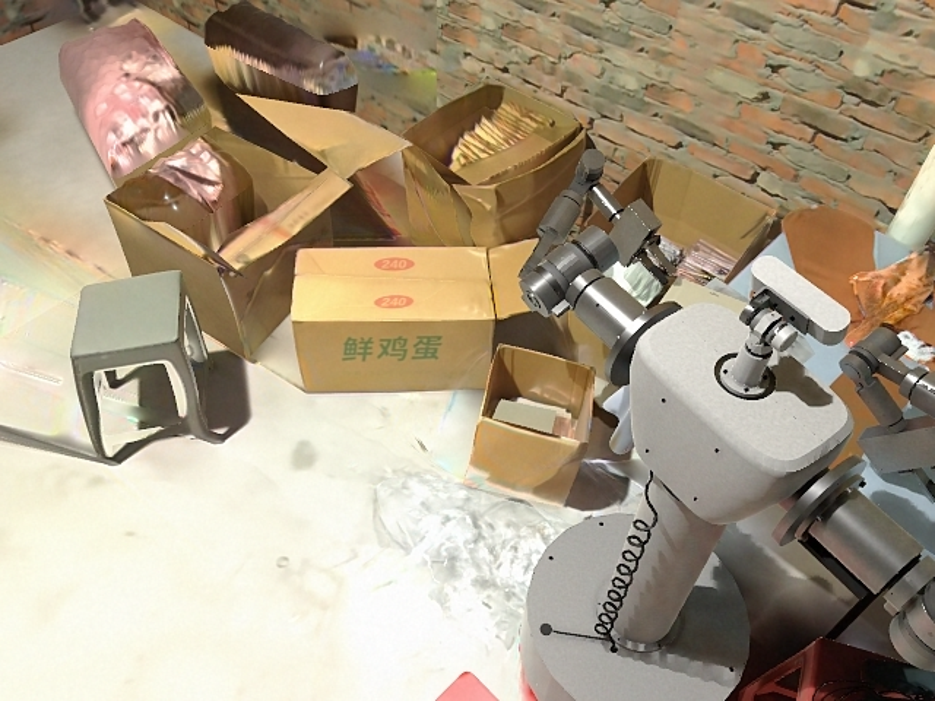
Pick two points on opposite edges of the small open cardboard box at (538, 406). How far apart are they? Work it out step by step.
True size ≈ 42.3 cm
Opposite edges: (517, 497), (551, 355)
Size in the image = √((551 − 517)² + (497 − 355)²) = 146 px
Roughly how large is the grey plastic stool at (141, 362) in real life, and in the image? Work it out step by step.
True size ≈ 48.5 cm
Opposite edges: (124, 279), (157, 437)
Size in the image = √((157 − 124)² + (437 − 279)²) = 161 px
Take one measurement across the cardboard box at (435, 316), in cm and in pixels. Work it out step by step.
True size ≈ 68.0 cm
Opposite edges: (292, 323), (525, 313)
Size in the image = √((525 − 292)² + (323 − 313)²) = 233 px
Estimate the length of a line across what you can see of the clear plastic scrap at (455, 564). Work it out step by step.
True size ≈ 34.7 cm
Opposite edges: (442, 607), (478, 491)
Size in the image = √((478 − 442)² + (607 − 491)²) = 121 px
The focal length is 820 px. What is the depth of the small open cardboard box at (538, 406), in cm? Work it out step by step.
Distance = focal length × true size / size in the image = 820 × 42.3 / 146 = 237.6 cm
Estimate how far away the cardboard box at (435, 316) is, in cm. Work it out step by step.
Distance = focal length × true size / size in the image = 820 × 68.0 / 233 = 239.3 cm
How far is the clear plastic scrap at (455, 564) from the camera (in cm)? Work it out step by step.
Distance = focal length × true size / size in the image = 820 × 34.7 / 121 = 235.2 cm
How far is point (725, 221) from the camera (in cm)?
251.8
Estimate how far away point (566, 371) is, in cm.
235.0
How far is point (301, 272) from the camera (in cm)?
248.7
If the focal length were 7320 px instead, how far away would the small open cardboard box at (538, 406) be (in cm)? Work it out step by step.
Distance = focal length × true size / size in the image = 7320 × 42.3 / 146 = 2120.8 cm
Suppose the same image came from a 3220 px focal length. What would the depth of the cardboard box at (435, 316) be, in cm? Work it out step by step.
Distance = focal length × true size / size in the image = 3220 × 68.0 / 233 = 939.7 cm
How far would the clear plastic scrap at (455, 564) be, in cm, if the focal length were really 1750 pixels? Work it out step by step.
Distance = focal length × true size / size in the image = 1750 × 34.7 / 121 = 501.9 cm
